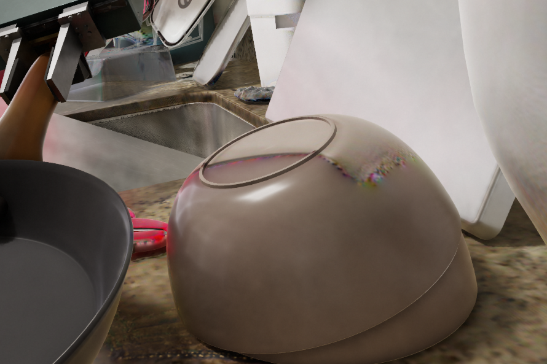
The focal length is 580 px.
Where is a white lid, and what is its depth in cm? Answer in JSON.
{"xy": [181, 14], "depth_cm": 105.3}
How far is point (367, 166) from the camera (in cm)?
24.2
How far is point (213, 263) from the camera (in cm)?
24.5
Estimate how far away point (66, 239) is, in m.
0.322
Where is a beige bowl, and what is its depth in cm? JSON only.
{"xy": [308, 267], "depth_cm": 22.6}
